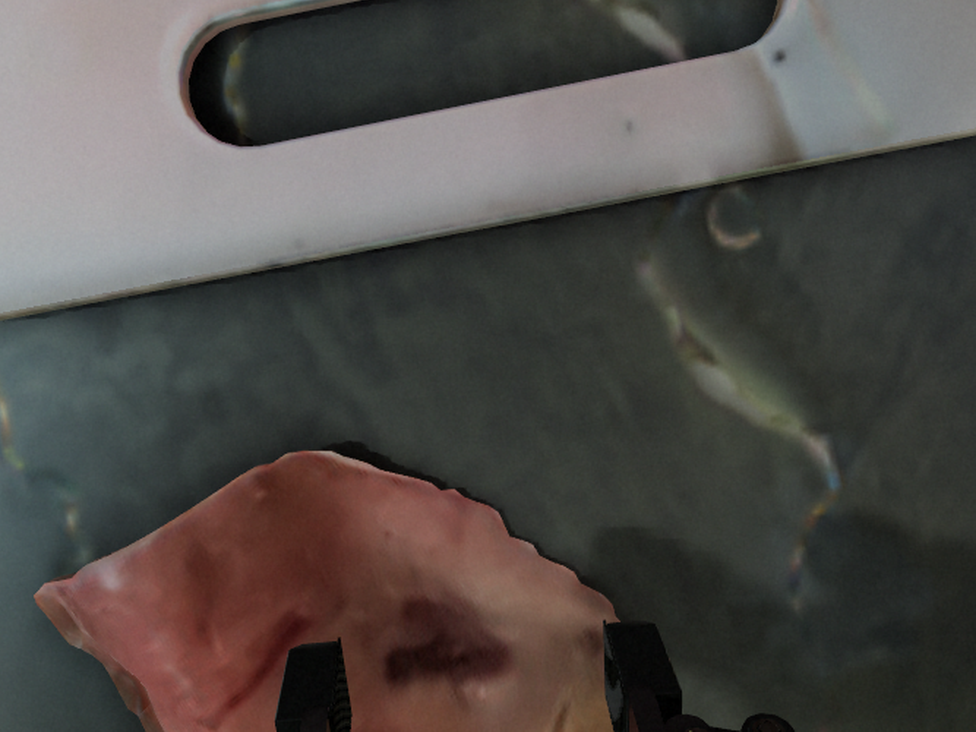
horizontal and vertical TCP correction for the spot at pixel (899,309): 4.3 inches right, then 1.1 inches up
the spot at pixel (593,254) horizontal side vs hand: Right
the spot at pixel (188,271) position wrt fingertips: 2.4 inches left, then 1.6 inches up, then 3.3 inches forward
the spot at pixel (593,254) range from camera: 9.7 inches
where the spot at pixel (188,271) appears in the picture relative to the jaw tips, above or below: Above
